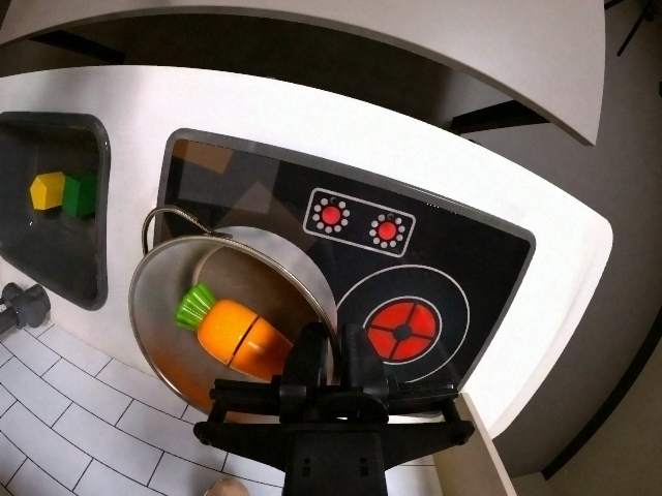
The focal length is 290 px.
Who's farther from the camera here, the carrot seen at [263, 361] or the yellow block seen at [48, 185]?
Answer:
the yellow block
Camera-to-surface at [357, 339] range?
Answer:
approx. 124 mm
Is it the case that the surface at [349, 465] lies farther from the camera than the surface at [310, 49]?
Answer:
no
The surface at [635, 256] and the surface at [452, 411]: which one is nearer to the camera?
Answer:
the surface at [452, 411]
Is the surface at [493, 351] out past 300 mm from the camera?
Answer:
no
